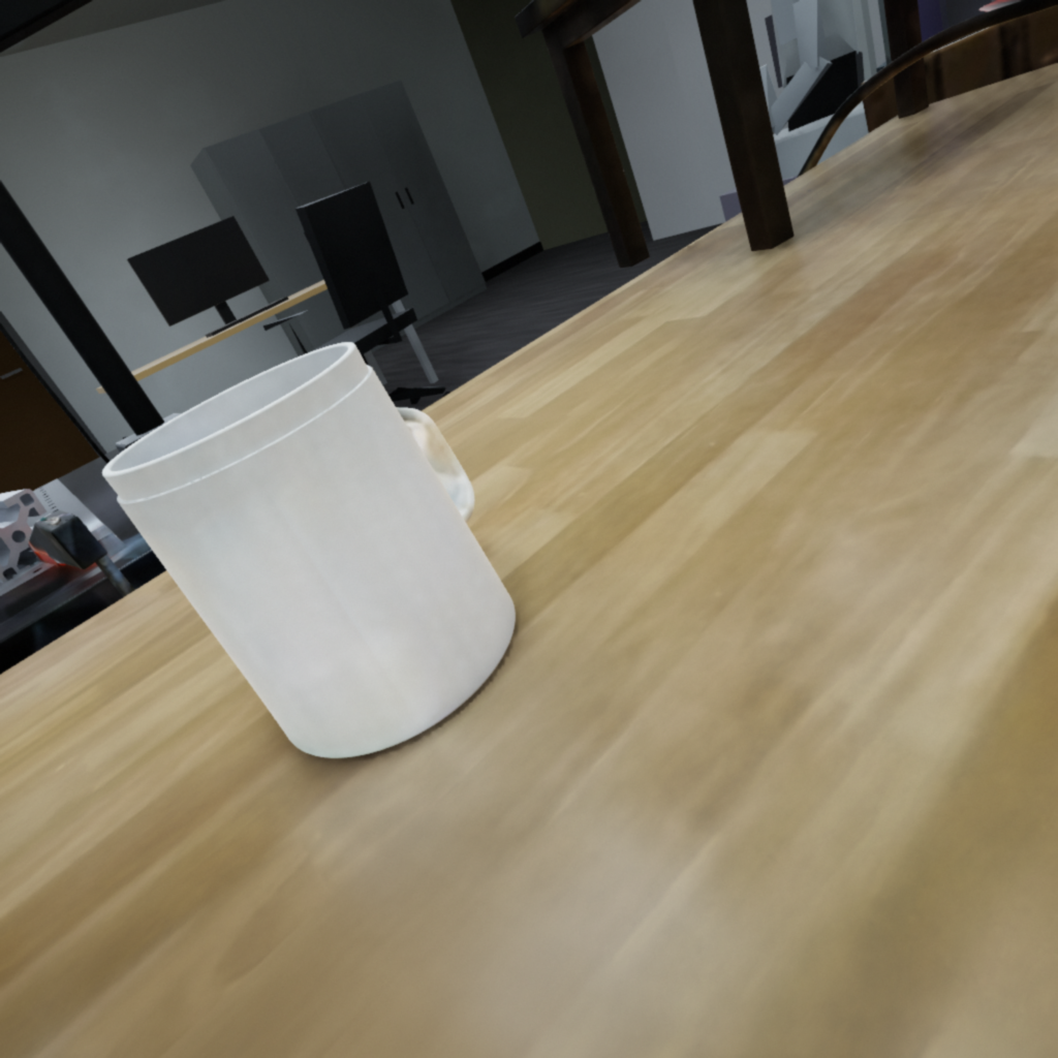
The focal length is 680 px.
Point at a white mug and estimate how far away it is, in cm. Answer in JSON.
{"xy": [337, 525], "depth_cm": 14.5}
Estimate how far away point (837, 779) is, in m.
0.11
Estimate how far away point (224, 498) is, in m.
0.14
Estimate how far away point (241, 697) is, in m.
0.22
